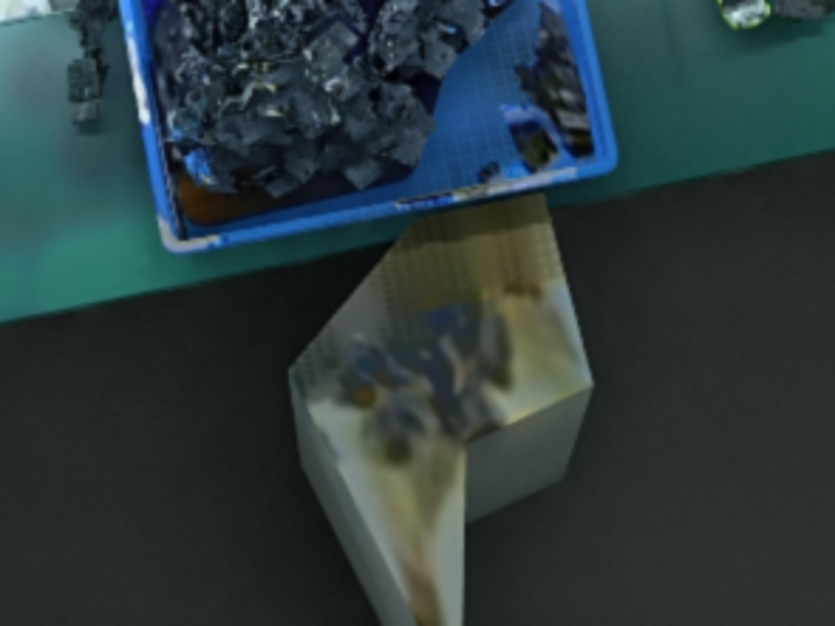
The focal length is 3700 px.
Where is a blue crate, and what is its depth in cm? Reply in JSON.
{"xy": [493, 140], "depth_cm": 457.3}
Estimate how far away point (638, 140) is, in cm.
458.5
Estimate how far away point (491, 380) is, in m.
4.46
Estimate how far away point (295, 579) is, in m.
5.16
